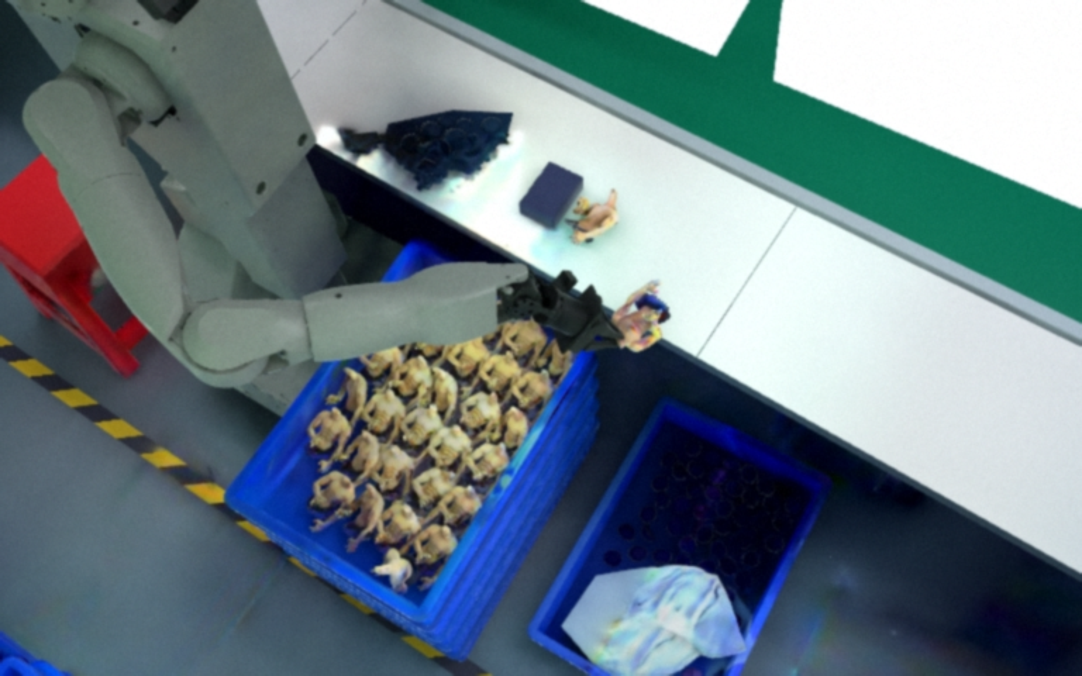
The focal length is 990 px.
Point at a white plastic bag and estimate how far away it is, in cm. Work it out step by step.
Position in the image: (651, 607)
Edges: (569, 635), (732, 608)
Size in pixels = √((732 − 569)² + (635 − 608)²) = 165 px
True size ≈ 36.1 cm
Distance from the camera = focal length × true size ÷ size in pixels = 990 × 36.1 ÷ 165 = 216.6 cm
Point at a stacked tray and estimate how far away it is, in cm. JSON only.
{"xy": [560, 426], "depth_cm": 202.0}
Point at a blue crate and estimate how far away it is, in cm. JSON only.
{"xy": [719, 434], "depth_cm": 237.4}
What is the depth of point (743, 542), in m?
2.29
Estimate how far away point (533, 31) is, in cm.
202.0
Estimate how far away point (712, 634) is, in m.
2.13
